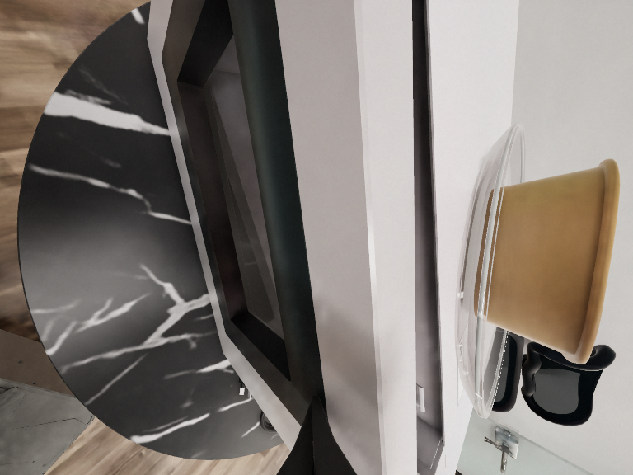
The distance between the lens and the glass turntable plate located at (481, 387) is five inches.
The camera is separated from the spot at pixel (618, 359) by twenty-three inches.
The distance between the camera and the spot at pixel (211, 150) comes out to seven inches.
The distance from the camera to the spot at pixel (452, 263) is five inches.
